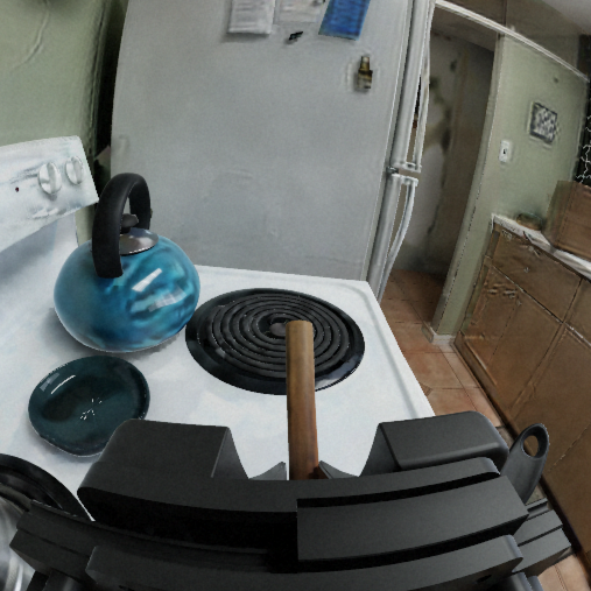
Operator: Estimate how far from the lens the blue kettle @ <140, 316> is. Answer in cm. Answer in JSON.
Robot: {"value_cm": 32.4}
Operator: Checking: how far is the wooden spoon @ <300, 333> from my camera right now? Answer in cm. Answer in JSON.
Robot: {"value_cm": 16.5}
Operator: Depth ordering question: the surface at <42, 273> in front of the surface at <550, 211> relative to the camera? Answer in JSON.
Robot: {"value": true}
